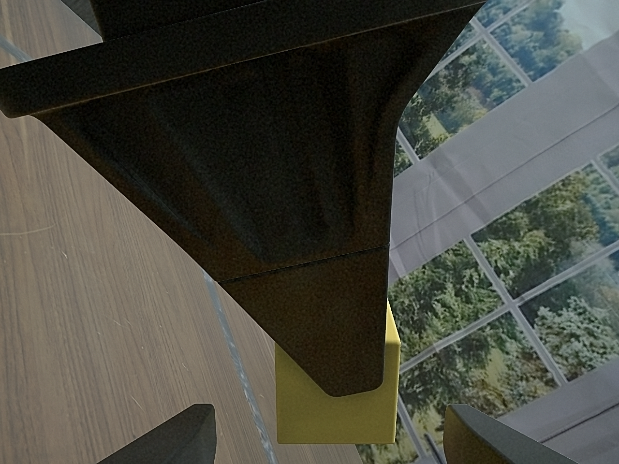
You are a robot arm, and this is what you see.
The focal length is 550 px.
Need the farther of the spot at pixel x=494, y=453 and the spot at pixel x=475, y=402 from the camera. The spot at pixel x=475, y=402 is more distant.
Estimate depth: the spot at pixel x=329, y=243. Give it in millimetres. Estimated at 86 mm.
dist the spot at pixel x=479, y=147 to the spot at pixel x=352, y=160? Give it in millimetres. Looks like 812 mm.
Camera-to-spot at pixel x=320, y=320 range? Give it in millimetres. I'd say 95 mm.
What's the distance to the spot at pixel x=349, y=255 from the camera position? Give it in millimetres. 87 mm.
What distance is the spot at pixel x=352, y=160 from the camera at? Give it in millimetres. Approximately 78 mm.
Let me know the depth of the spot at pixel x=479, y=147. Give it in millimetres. 841 mm or so.
